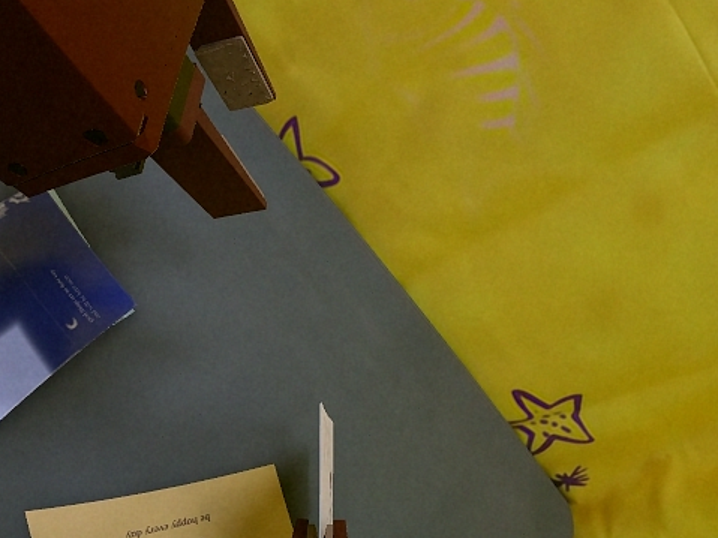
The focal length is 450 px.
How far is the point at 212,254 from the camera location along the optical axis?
28.6 cm

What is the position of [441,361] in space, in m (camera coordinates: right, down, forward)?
(0.072, 0.081, 0.386)

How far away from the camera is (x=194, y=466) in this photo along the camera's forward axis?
0.216 m

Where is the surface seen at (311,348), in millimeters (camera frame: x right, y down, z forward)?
(-32, 54, 303)

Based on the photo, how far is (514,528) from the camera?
35.3 cm

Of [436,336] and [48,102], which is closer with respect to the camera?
[48,102]

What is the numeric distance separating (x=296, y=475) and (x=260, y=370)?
0.069 metres

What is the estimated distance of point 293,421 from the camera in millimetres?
268

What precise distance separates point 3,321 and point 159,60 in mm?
178

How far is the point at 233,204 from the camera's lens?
0.168 m

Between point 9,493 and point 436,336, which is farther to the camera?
point 436,336

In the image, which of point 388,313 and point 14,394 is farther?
point 388,313

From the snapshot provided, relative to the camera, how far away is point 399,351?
1.174 feet

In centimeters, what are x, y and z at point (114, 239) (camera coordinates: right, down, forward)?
(-14.6, -1.9, 24.4)

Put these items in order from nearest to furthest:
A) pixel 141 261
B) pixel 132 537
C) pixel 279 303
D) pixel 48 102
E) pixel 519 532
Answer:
pixel 48 102
pixel 132 537
pixel 141 261
pixel 279 303
pixel 519 532

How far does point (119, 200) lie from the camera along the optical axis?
256 mm

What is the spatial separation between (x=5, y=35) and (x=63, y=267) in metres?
0.197

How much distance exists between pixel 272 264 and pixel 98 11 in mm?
255

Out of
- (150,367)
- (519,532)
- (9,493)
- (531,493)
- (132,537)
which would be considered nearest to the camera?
(9,493)

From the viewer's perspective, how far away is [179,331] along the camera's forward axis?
0.247 meters

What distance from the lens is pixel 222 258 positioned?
0.950ft

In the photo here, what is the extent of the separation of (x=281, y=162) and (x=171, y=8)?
279 mm

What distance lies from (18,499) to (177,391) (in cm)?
10.7
